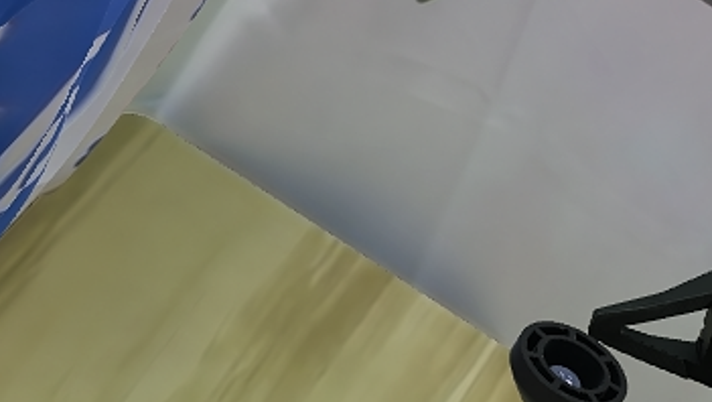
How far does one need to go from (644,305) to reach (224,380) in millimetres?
554

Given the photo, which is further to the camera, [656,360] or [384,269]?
[384,269]

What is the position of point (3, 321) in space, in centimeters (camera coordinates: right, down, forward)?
(-21.4, 7.3, 204.1)

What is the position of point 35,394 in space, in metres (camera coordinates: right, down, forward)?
(-0.191, 0.115, 2.003)

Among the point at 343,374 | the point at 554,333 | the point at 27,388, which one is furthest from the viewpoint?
the point at 343,374

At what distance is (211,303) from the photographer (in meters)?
2.15

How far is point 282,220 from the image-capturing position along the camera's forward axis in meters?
2.25

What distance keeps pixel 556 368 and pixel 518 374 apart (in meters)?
0.03

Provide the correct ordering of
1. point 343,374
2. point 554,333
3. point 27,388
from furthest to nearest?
point 343,374 → point 27,388 → point 554,333

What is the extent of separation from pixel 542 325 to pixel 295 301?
63.7 centimetres

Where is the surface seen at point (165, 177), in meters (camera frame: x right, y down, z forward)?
(-0.126, -0.015, 2.229)

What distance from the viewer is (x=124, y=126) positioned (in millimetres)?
2252

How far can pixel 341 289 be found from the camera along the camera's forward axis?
2223 millimetres

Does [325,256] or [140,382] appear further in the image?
[325,256]

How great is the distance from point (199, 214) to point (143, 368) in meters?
0.18

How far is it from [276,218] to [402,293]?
0.321 feet

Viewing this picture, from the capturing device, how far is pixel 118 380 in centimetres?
204.7

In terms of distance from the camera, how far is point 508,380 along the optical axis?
7.311 feet

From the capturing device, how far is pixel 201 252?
2184 mm

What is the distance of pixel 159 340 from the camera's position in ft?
6.87

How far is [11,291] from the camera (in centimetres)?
206.6

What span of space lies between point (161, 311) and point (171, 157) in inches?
6.48
